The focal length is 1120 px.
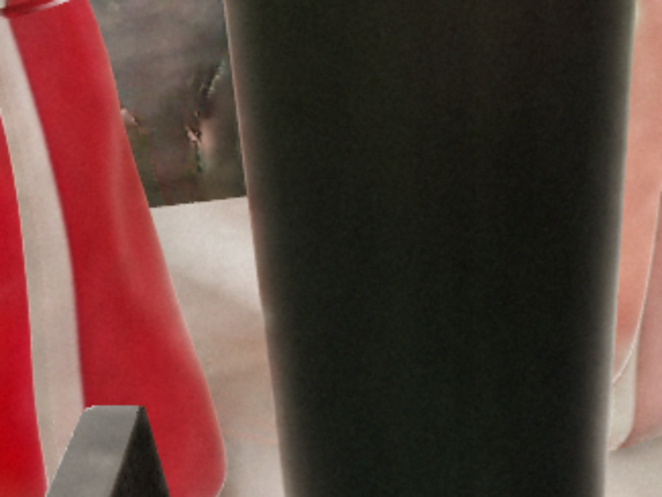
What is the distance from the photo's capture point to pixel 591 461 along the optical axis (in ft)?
0.44

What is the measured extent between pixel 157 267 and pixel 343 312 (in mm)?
354

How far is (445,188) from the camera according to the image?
4.33 inches

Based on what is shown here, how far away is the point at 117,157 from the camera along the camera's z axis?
439mm

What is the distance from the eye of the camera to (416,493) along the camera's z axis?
0.13 meters

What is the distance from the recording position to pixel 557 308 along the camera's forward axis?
0.12 meters

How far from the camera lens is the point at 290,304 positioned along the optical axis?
0.12 metres

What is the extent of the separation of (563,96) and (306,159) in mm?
26

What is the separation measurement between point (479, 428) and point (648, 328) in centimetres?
39.4

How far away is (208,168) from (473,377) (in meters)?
0.93

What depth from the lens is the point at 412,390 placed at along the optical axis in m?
0.12

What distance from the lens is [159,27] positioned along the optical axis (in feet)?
3.21

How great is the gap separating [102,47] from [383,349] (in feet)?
1.14

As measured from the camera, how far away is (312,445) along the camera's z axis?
13.2 cm

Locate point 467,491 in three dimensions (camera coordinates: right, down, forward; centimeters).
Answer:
(1.5, 2.8, 12.6)

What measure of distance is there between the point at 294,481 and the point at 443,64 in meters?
0.06

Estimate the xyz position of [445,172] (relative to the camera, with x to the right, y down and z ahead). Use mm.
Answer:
(11, -7, 109)

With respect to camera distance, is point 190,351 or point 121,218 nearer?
point 121,218

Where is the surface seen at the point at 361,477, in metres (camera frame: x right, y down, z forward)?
(0.003, 0.026, 0.129)
